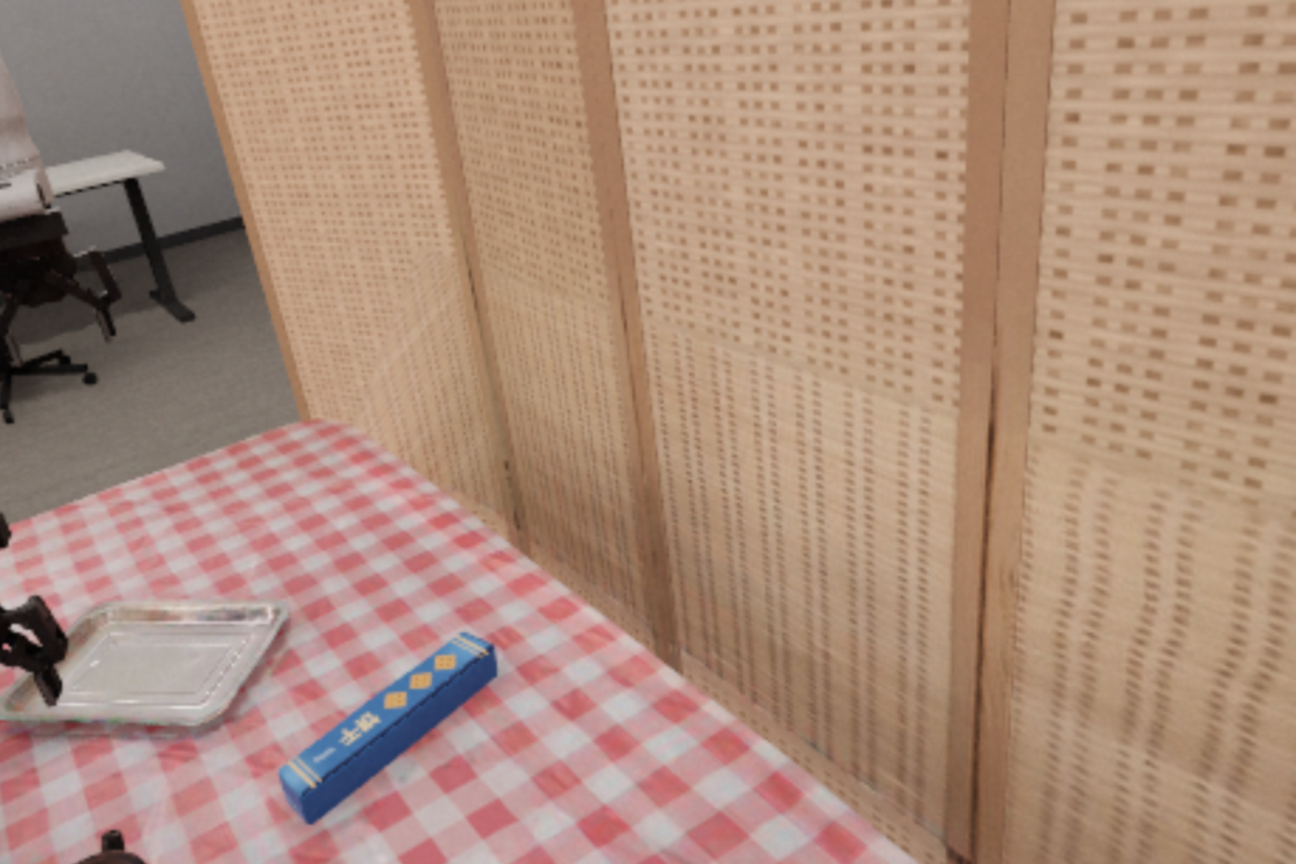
1. What distance separates the long blue cookie package at (320, 766) from the metal tray at (136, 667)? No need to be exact.
Around 33 centimetres
2. From the camera's point of view, is the long blue cookie package or the metal tray farther away?
The metal tray
3. Please estimate the real-world length of the long blue cookie package, taking its longest visible dimension. No need to be exact.
Around 22 centimetres
4. Would you say the long blue cookie package is wider than 2.8 centimetres? Write 1 for yes and 0 for no.
1
